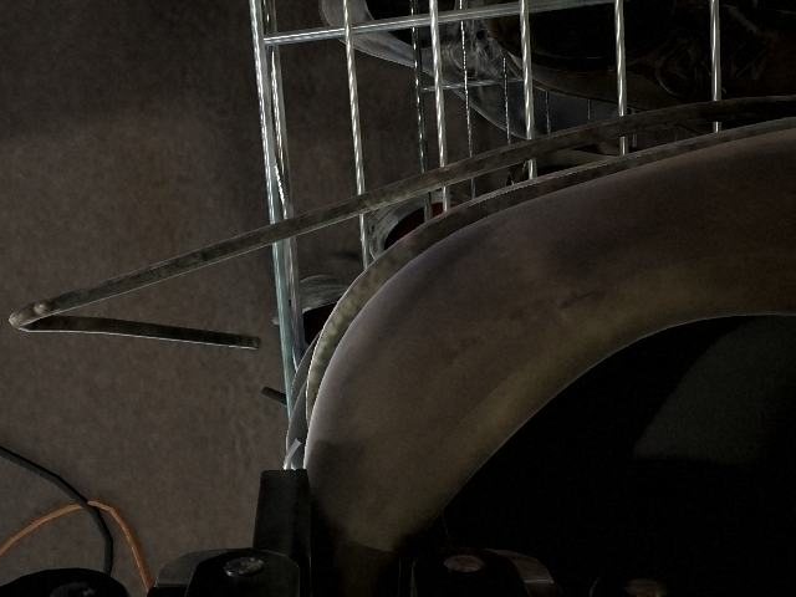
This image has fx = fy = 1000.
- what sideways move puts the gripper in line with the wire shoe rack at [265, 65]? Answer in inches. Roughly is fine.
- For the fingers to line up with the wire shoe rack at [265, 65], the hand should shift 1 inch left.
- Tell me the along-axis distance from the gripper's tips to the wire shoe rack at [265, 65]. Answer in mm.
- The remaining forward travel before the fingers are even with the wire shoe rack at [265, 65] is 217 millimeters.
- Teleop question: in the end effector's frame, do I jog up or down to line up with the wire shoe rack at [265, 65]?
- In the gripper's own frame, the vertical direction toward the wire shoe rack at [265, 65] is up.
